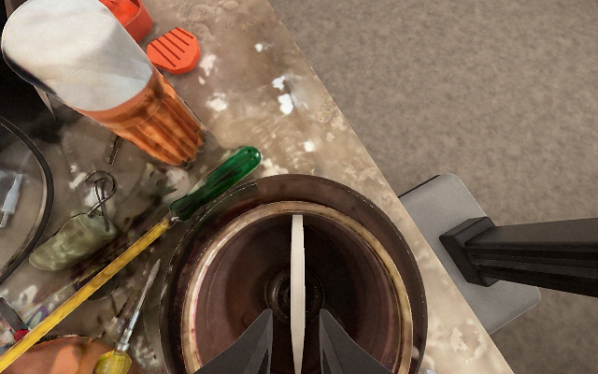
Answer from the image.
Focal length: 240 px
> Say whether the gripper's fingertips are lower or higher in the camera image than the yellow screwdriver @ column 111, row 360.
Higher
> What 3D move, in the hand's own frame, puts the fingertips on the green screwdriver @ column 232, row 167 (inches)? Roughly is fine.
left: 2, up: 2, forward: 5
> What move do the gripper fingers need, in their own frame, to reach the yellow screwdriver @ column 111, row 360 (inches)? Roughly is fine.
left: 5, down: 3, forward: 2
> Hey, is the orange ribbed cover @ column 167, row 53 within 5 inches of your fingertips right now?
Nope
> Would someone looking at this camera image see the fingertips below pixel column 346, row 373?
Nope
